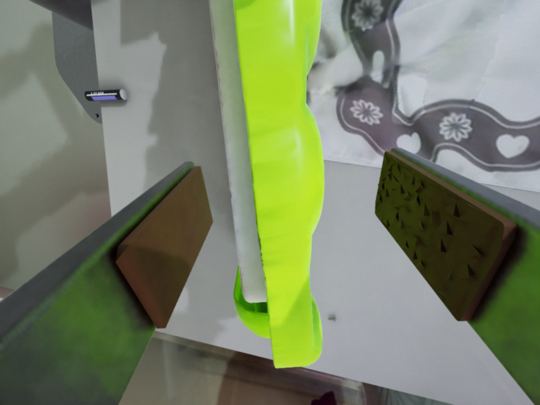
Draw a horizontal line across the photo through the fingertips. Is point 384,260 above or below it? In the photo, point 384,260 is below the fingertips.
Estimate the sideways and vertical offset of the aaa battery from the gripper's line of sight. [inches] Before approaching the aaa battery, the arm must first move 7.6 inches left and 1.0 inches up.
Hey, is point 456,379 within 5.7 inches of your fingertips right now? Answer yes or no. no
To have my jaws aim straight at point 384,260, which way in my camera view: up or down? In image space, the end effector points at point 384,260 after moving down.
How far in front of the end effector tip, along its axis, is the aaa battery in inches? In the pointing direction, the distance still to close between the jaws and the aaa battery is 7.0 inches.
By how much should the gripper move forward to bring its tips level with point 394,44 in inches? For the fingertips to be even with point 394,44, the arm must advance 5.8 inches.
